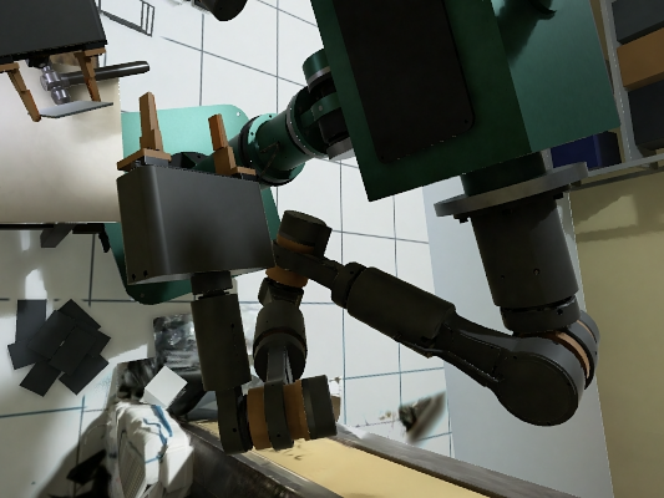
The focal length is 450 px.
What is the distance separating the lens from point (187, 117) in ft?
4.102

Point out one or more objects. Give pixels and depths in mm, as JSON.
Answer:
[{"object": "rectangular panel", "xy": [46, 112], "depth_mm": 516}, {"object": "black panel", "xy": [74, 310], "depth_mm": 1223}]

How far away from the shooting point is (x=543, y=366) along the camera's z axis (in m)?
0.469

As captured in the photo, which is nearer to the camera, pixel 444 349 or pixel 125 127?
pixel 444 349

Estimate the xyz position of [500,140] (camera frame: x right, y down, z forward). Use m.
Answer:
(0.158, -0.103, 0.435)

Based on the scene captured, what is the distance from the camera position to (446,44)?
44.7 centimetres

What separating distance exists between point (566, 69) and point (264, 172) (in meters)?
0.533

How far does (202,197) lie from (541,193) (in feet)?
1.118

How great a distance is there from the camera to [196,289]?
38.4 centimetres

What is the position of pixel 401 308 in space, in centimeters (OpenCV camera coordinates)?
(8.3, 7.1, 54.6)

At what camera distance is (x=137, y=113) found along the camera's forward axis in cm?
116.5

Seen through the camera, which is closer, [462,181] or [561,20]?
[561,20]

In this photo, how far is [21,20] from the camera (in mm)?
468

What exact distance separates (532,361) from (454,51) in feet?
1.052

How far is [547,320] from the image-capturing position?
51.0 centimetres

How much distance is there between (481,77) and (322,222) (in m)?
0.301

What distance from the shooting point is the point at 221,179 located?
0.404 meters

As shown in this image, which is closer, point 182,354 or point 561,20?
point 561,20
